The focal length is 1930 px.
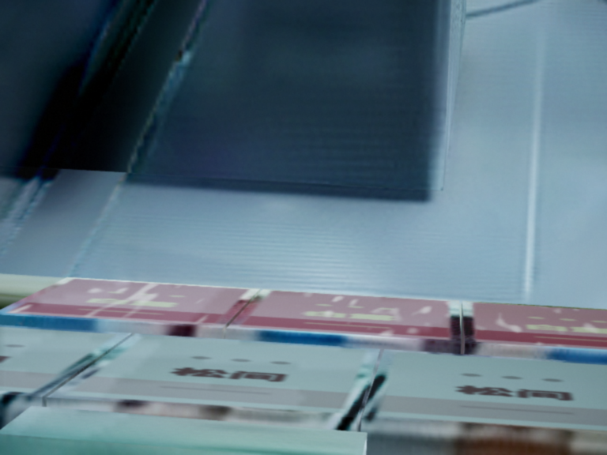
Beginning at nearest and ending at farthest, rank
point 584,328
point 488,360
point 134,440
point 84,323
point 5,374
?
point 134,440
point 5,374
point 488,360
point 84,323
point 584,328

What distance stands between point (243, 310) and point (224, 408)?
14.4 cm

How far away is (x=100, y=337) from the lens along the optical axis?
408 mm

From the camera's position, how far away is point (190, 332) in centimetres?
43.6

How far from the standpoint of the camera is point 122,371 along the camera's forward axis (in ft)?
1.189

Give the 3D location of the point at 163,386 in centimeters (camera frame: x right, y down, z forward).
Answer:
(-2.5, 2.9, 34.7)

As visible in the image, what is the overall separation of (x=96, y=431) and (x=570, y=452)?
4.07 inches

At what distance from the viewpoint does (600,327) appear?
1.558 feet

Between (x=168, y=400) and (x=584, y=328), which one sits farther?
(x=584, y=328)

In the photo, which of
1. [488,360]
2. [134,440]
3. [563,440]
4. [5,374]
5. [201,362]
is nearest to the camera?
[134,440]

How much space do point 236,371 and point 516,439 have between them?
0.068m

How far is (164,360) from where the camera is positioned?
0.379 meters

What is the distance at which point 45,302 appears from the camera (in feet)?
1.534

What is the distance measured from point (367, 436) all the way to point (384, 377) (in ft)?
0.157

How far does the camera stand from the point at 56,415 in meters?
0.258

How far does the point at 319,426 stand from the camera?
32.6 centimetres

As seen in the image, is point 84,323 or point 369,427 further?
point 84,323

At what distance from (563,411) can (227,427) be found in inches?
4.06

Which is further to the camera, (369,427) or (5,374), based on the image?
(5,374)

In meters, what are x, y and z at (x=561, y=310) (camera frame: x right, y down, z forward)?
(0.068, 0.022, 0.507)

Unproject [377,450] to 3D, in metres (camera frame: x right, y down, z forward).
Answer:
(0.012, 0.038, 0.325)

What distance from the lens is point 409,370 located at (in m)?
0.383

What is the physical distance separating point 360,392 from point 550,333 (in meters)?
0.116
